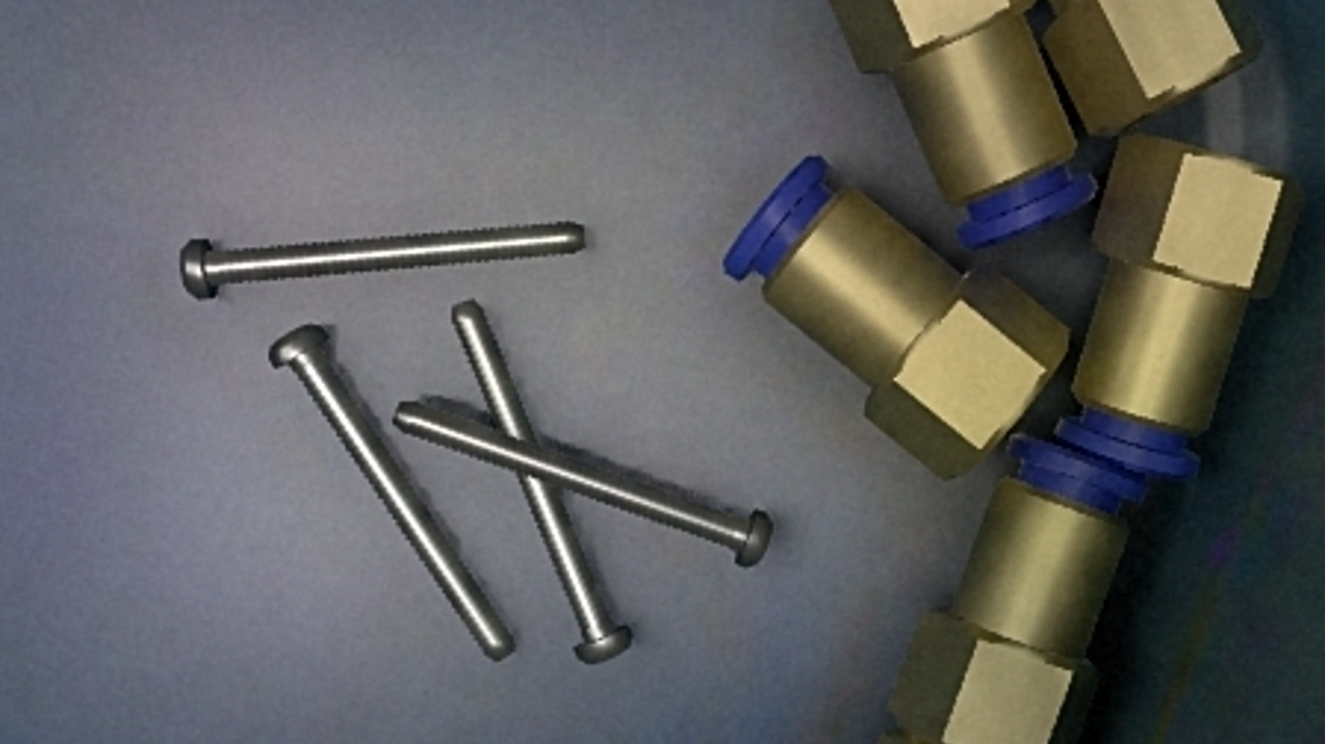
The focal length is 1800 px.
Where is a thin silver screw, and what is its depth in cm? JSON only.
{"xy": [414, 417], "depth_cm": 14.8}
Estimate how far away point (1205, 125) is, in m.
0.159
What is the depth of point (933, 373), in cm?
14.4
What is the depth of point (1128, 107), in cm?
14.5
